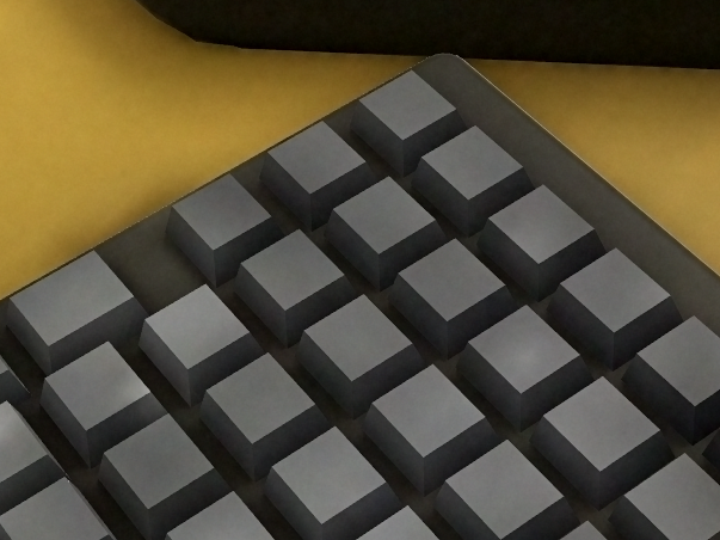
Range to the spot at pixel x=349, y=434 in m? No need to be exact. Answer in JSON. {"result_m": 0.30}
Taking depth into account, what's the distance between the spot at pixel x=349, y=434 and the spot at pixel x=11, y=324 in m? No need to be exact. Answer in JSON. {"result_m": 0.06}
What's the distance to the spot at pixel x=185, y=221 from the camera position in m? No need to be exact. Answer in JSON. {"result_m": 0.33}
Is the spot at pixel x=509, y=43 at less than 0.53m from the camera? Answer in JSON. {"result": true}
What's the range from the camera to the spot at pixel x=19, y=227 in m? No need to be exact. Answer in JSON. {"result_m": 0.36}
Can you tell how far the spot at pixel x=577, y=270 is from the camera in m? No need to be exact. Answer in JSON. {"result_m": 0.32}
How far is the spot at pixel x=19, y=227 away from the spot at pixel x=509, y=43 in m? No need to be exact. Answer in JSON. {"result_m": 0.10}
